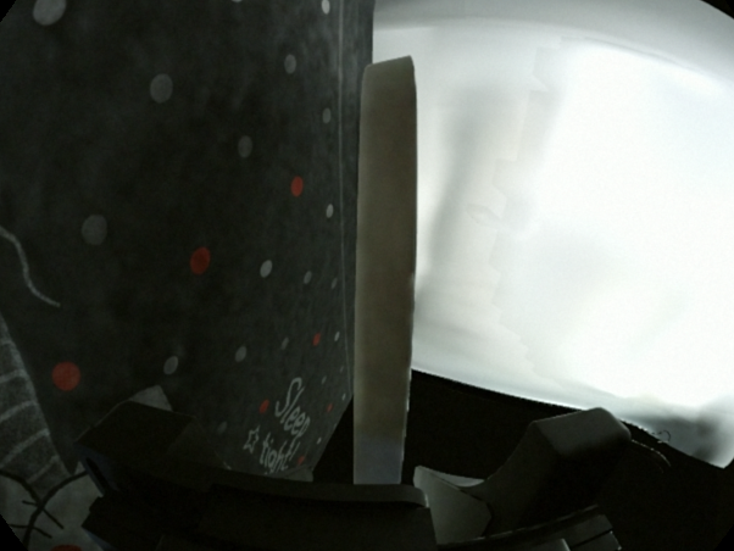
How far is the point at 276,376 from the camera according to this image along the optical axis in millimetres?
193

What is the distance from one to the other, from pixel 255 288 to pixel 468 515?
13.3 cm

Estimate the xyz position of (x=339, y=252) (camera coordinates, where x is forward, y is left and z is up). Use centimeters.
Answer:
(23.4, 2.1, 1.7)

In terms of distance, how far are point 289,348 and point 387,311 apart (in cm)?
12.1

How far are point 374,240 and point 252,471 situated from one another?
19.6cm

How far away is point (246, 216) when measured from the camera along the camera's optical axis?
0.126 m

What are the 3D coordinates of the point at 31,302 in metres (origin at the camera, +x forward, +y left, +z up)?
(0.045, 0.089, -0.008)

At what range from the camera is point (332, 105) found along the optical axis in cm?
15.8

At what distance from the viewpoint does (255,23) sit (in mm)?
84

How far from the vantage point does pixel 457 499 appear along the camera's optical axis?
73mm

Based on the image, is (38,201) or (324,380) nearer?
(38,201)

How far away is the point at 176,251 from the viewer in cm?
9.4

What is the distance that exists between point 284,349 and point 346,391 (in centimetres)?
20.6

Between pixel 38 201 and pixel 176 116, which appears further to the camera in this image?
pixel 176 116

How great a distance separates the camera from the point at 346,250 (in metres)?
0.245

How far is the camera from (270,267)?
15.4 centimetres

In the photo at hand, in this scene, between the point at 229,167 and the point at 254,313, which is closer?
the point at 229,167

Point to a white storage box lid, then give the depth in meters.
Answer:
[383, 142], 0.097 meters
